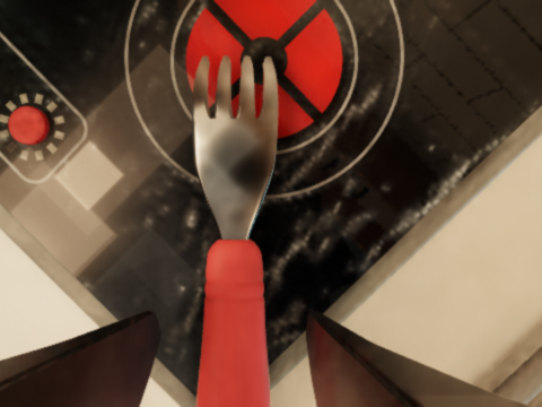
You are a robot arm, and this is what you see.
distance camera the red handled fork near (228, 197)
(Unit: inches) 3.9 inches.
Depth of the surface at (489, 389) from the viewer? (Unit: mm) 115 millimeters.
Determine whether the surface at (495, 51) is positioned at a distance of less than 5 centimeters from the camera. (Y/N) N.
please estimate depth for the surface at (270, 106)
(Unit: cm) 9.6 centimeters.
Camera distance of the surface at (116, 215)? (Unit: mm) 108 millimeters.
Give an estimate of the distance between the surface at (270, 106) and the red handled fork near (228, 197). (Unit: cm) 2.9 centimeters.
